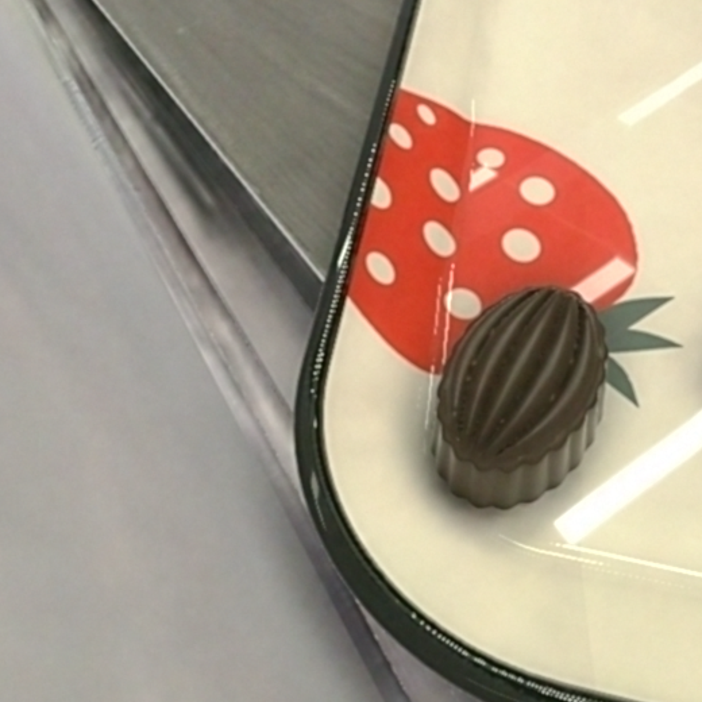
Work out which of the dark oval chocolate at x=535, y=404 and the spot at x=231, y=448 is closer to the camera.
the dark oval chocolate at x=535, y=404

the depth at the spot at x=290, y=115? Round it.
The spot at x=290, y=115 sits about 16 cm away.

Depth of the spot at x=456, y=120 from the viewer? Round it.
13 cm from the camera.

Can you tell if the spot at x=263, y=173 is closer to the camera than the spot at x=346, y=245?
No.

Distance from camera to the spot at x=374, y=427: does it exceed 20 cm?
No.

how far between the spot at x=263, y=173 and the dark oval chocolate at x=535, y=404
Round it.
Around 11 cm.

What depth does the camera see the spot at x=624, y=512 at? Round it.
I'd estimate 8 cm.

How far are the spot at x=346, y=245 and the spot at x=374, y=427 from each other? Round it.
About 4 cm, straight-line.

